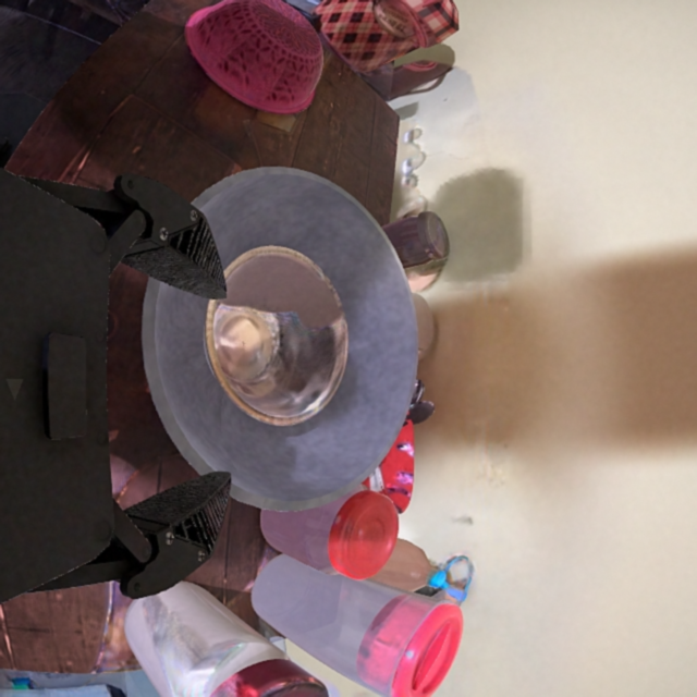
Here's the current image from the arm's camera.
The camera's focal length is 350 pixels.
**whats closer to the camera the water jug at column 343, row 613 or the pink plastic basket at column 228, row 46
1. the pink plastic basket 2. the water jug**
2.

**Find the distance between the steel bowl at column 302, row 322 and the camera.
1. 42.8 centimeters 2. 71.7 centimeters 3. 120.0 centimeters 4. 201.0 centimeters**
1.

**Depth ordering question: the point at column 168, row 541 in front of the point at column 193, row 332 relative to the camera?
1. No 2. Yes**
2.

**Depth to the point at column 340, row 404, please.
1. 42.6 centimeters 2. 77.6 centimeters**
1.

